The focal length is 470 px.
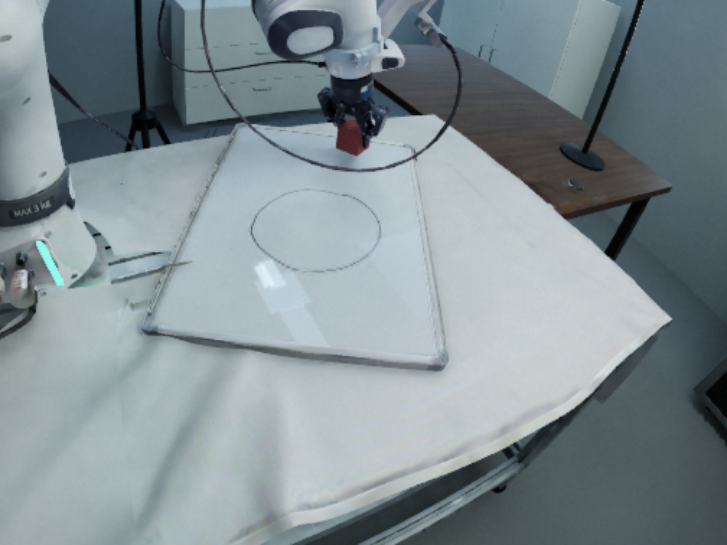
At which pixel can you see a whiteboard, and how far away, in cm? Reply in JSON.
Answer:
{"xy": [293, 293], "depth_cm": 62.7}

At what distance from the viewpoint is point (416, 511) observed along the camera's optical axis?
3.778 ft

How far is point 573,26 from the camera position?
6.378 feet

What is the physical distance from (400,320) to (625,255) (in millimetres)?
2125

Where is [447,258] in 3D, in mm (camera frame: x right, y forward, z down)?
(139, 757, -22)

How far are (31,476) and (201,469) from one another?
0.194 metres

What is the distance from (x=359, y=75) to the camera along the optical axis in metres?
0.710

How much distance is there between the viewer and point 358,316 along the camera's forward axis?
0.616m

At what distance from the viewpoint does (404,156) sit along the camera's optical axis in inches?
38.13

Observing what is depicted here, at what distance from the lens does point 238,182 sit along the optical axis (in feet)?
2.631

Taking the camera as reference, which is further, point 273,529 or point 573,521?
point 573,521

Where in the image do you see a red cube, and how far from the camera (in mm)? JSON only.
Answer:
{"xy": [346, 131], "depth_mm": 854}

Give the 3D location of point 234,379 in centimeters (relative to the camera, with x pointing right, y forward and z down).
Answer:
(-14.9, 51.6, 12.5)

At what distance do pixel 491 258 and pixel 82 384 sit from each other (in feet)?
2.124

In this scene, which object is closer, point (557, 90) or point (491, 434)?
point (491, 434)

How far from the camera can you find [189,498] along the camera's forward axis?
40.2cm

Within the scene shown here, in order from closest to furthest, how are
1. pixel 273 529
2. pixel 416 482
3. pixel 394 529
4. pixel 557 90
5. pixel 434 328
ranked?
pixel 273 529 → pixel 416 482 → pixel 434 328 → pixel 394 529 → pixel 557 90

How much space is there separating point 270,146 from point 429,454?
26.75 inches

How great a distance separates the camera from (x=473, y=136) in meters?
1.213
